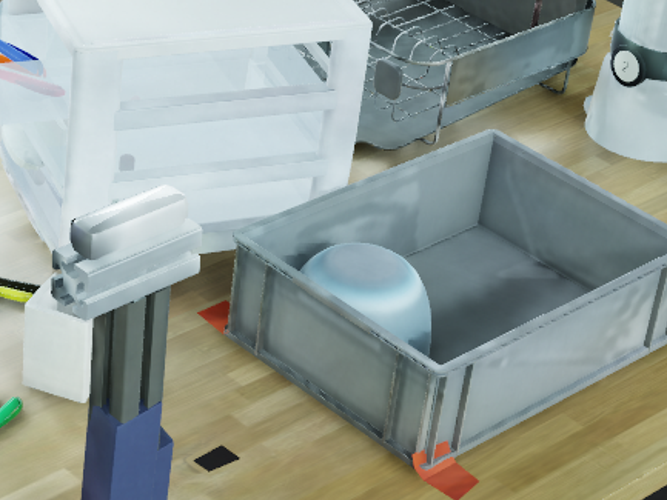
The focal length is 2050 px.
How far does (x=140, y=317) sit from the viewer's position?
1.442m

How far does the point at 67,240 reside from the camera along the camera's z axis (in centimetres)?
207.0

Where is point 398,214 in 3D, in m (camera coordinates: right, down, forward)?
(0.070, -0.038, 2.231)

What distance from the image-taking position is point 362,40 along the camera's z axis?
208.0 cm

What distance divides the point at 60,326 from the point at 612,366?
58.0 cm

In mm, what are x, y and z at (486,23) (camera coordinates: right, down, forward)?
(200, -297, 2702)

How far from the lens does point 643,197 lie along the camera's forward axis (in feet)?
8.077

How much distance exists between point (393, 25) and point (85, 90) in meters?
0.818

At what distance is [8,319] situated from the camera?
82.60 inches

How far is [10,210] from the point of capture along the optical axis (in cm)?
227.8

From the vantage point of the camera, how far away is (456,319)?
2183 millimetres

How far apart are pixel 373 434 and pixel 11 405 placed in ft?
1.150

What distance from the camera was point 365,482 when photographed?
1.937 metres

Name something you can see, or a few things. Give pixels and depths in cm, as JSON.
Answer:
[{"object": "gray plastic bin", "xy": [472, 226], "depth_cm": 234.7}]
